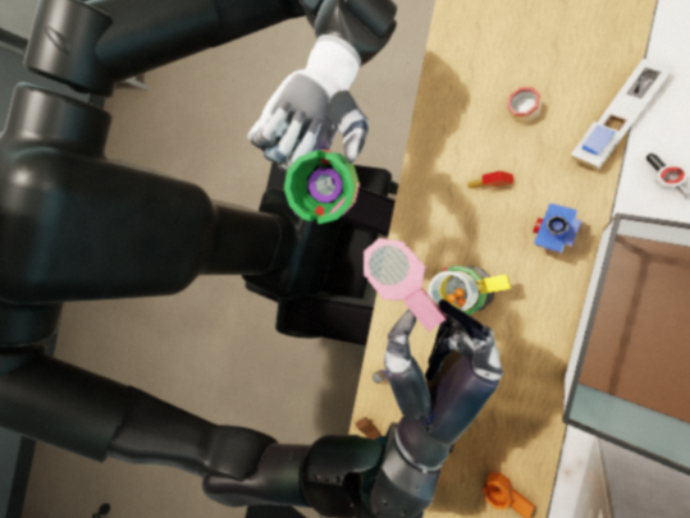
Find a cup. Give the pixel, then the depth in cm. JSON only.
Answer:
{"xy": [530, 105], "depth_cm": 52.5}

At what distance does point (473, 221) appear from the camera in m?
0.565

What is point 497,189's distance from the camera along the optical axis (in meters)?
0.549

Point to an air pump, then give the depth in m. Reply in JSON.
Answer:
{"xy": [552, 237], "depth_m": 0.455}

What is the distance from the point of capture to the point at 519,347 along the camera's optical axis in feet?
1.759

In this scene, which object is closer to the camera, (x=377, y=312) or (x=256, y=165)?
(x=377, y=312)

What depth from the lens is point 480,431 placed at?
55.9cm

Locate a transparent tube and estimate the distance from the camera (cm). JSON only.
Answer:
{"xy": [324, 182], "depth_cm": 37.4}

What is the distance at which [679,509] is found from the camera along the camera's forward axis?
0.361m

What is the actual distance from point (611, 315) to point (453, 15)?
0.479m

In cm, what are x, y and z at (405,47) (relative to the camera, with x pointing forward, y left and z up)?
(141.7, -22.6, 81.4)

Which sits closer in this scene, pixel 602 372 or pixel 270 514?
pixel 602 372

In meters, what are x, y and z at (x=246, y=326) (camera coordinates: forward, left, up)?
(1.777, 0.468, -0.310)

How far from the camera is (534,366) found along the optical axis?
528 mm

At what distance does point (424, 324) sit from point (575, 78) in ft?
1.365

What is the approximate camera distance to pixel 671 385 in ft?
1.502

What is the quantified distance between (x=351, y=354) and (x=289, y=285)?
74.0cm

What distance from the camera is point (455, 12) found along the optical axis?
579 millimetres

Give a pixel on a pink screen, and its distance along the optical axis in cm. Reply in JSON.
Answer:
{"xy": [396, 259], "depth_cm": 32.9}

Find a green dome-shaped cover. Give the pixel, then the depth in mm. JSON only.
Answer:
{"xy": [292, 189], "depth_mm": 336}

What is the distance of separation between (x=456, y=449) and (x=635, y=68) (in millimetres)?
548

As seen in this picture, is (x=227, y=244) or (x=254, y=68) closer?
(x=227, y=244)
